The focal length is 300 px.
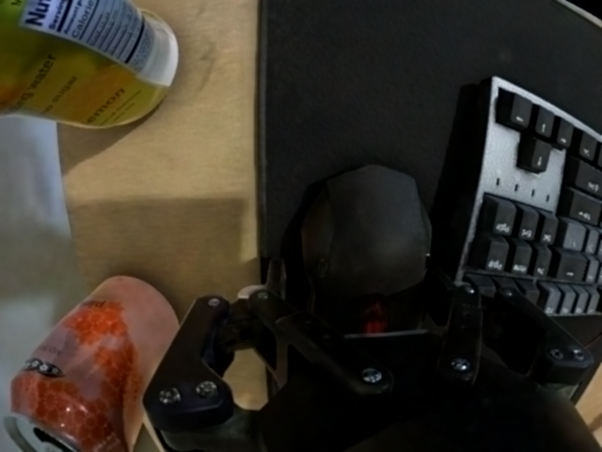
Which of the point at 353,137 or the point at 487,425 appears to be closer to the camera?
the point at 487,425

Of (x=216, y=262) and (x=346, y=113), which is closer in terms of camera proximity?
(x=346, y=113)

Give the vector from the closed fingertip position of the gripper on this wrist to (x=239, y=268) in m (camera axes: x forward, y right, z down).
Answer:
(0.003, -0.064, 0.001)

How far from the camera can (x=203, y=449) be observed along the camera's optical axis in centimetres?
6.3

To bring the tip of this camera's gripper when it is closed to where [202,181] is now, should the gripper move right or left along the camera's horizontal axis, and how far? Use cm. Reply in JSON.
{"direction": "left", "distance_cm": 8.1}

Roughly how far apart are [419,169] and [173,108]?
0.448 ft

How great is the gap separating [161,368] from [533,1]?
0.899 ft

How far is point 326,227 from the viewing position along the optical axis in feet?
0.44

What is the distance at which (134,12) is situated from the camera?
0.242 feet

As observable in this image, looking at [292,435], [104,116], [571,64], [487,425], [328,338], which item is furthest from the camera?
[571,64]

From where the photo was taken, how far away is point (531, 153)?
0.12m

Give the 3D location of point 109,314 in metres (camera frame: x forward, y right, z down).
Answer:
(0.124, -0.093, 0.043)

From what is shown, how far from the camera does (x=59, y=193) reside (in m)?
0.48

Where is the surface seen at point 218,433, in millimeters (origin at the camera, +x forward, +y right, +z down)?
(61, -20, 51)

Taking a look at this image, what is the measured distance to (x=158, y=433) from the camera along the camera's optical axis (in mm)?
62

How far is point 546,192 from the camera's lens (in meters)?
0.14

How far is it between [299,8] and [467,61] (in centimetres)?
9.6

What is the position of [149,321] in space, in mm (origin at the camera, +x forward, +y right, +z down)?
(144, -81, 51)

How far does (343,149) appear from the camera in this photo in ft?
0.49

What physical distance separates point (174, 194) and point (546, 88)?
0.793 ft

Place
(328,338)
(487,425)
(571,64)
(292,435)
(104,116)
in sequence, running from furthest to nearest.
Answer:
(571,64) > (104,116) > (328,338) > (292,435) > (487,425)

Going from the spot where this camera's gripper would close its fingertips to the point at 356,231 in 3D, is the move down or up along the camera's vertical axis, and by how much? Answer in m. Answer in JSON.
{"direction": "up", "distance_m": 0.021}

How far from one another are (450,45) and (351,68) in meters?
0.06

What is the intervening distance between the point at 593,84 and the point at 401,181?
7.50 inches

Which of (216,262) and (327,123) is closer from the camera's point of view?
(327,123)

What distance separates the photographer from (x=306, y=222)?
149 millimetres

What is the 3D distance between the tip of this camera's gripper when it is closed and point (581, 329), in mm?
262
